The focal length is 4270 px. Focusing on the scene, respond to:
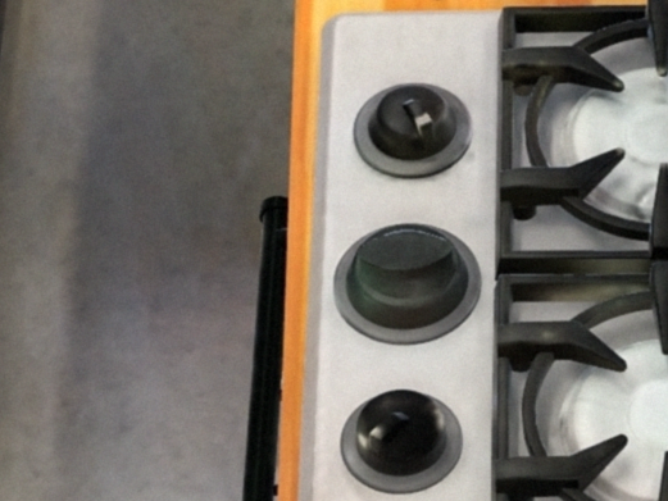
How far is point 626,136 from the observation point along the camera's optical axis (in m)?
1.762

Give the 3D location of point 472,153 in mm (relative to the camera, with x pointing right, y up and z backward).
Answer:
(57, 40, -1772)

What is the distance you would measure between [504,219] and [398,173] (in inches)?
2.21

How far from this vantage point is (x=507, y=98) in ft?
5.817

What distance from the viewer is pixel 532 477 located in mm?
1647

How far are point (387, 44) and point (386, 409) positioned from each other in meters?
0.201

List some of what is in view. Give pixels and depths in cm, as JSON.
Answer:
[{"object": "stove knob", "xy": [419, 291], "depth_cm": 171.2}]

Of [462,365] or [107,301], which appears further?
[107,301]

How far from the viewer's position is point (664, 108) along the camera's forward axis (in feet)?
5.805

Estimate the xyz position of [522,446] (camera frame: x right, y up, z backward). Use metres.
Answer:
(0.074, -0.077, -1.681)

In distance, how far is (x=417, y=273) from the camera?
1711 mm

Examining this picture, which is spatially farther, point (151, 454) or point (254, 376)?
point (151, 454)

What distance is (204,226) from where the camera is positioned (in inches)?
98.52

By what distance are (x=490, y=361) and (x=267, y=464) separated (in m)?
0.118

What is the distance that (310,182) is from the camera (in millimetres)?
1785

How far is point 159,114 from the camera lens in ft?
8.390

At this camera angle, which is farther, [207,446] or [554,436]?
[207,446]

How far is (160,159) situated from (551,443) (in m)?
0.885
